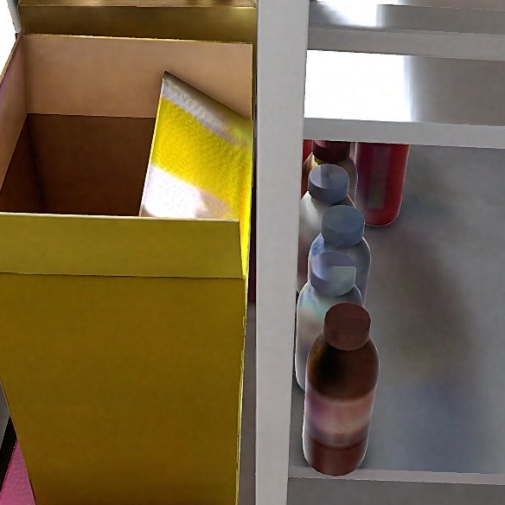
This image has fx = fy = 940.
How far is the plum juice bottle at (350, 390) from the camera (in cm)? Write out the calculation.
Real size ≈ 6.4 cm
Edge pixels: (305, 383), (375, 394)
Apparent size = √((375 − 305)² + (394 − 383)²) = 71 px
Distance from the camera = focal length × real size / apparent size = 940 × 6.4 / 71 = 84.7 cm
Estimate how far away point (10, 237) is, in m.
0.65
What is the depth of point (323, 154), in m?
1.03
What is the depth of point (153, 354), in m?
0.78
